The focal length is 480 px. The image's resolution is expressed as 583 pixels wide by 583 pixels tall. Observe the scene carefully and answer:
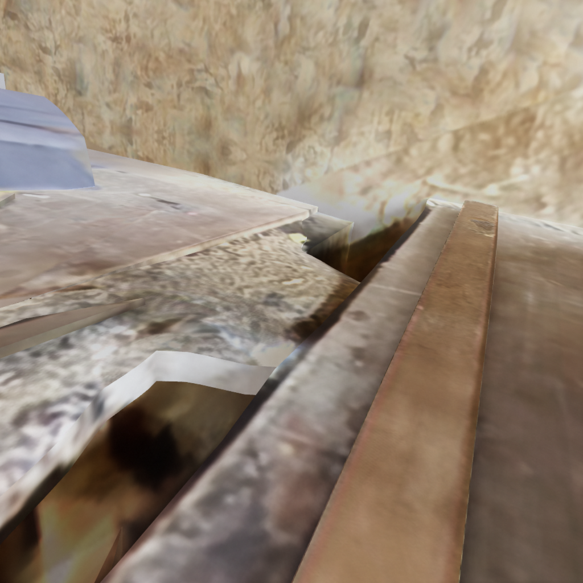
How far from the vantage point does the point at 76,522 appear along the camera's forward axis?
0.340 m

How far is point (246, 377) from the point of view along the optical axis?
282mm

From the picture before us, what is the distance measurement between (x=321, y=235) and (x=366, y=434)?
0.463 meters

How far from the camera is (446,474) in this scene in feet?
0.602

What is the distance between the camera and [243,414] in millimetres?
218

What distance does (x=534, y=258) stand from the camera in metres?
0.473

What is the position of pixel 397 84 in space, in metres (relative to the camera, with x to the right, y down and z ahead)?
(0.142, -0.277, 0.643)

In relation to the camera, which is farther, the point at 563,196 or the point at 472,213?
the point at 563,196

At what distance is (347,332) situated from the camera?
0.297 meters

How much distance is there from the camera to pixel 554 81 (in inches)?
22.64

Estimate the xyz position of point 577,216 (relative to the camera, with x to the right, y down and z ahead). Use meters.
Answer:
(0.360, -0.094, 0.606)

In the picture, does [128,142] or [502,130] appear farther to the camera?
[128,142]

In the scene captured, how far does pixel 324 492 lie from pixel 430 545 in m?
0.043

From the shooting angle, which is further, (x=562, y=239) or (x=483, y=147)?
(x=483, y=147)

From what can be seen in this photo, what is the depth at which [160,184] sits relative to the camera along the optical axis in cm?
72.5

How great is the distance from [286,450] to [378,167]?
553mm

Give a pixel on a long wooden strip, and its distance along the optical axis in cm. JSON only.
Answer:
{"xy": [363, 530], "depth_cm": 15.7}

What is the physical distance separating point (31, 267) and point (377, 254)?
1.608 ft
